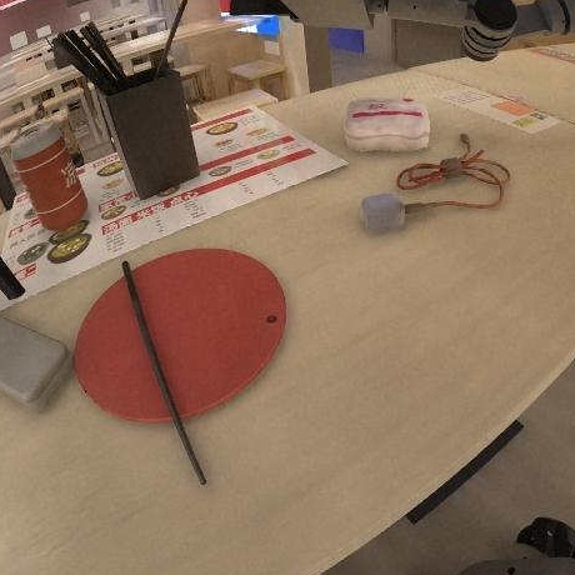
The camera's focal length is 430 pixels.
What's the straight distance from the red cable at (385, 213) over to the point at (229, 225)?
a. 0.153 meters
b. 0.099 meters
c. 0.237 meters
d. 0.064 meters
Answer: a.
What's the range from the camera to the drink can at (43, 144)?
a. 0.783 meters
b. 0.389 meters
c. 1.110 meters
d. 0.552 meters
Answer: b.
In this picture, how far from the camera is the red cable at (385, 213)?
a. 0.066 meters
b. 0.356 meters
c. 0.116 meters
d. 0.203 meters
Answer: b.
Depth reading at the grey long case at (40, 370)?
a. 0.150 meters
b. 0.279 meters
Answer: b.
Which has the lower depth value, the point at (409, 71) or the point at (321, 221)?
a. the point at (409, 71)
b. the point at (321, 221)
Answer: b.
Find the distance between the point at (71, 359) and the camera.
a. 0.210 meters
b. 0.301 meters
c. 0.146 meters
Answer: b.
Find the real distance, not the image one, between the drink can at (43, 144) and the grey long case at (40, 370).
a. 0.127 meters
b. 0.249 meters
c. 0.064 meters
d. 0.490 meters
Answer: b.
